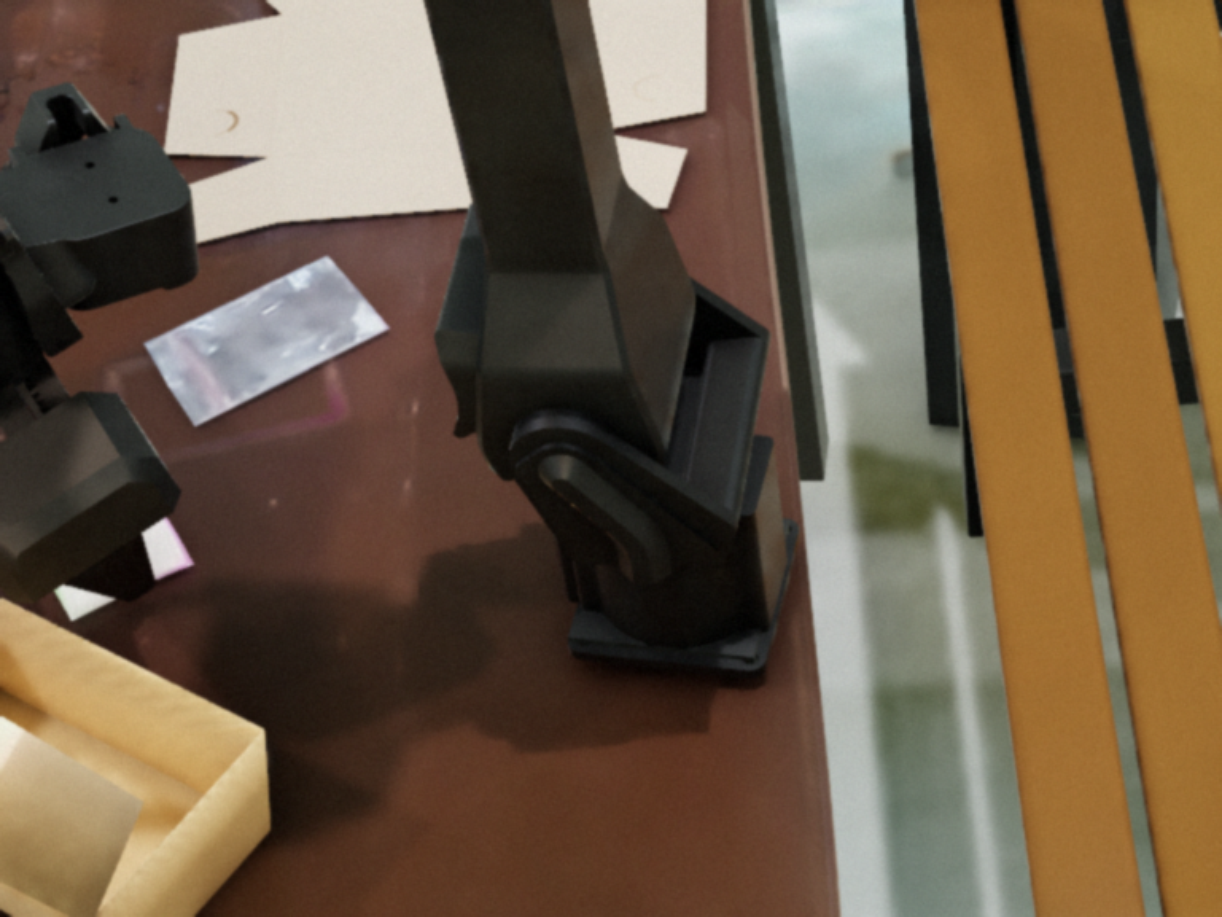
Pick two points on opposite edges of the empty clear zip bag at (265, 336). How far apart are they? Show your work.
Physical size ~ 7.7 cm
Edges: (168, 385), (357, 291)
Apparent size = sqrt((357 - 168)**2 + (385 - 291)**2) = 211 px
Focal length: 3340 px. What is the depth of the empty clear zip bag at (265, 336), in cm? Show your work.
Distance from the camera = focal length * physical size / apparent size = 3340 * 7.7 / 211 = 121.9 cm
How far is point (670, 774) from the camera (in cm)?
104.3
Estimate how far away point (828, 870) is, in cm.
101.1
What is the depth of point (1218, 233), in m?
1.56
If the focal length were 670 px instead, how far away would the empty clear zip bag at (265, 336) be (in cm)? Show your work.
Distance from the camera = focal length * physical size / apparent size = 670 * 7.7 / 211 = 24.5 cm
